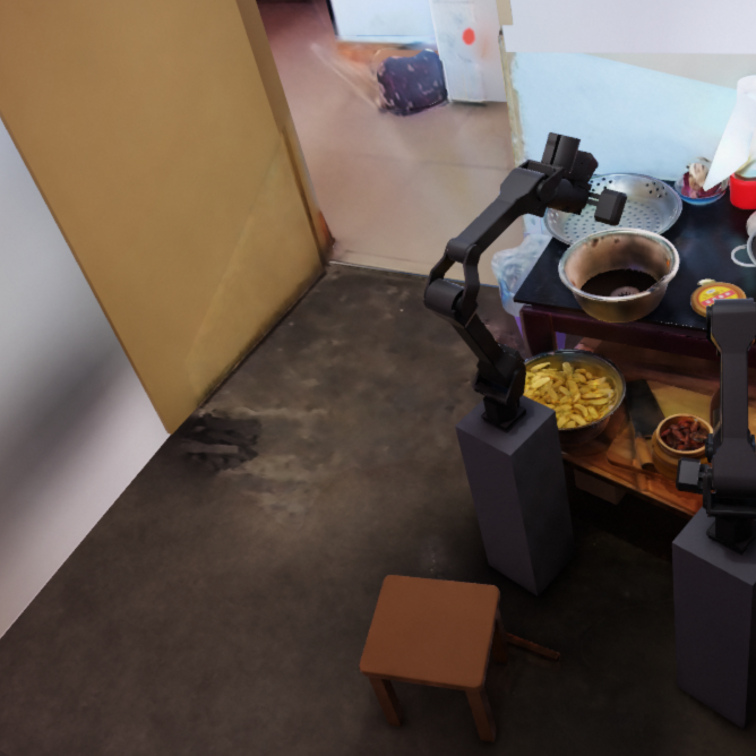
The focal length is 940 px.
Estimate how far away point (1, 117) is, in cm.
210.8
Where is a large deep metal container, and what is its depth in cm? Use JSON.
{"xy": [636, 252], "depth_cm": 206.0}
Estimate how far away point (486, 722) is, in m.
1.818
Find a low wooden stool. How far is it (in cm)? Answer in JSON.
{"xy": [420, 623], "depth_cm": 184.1}
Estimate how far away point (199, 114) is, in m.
2.578
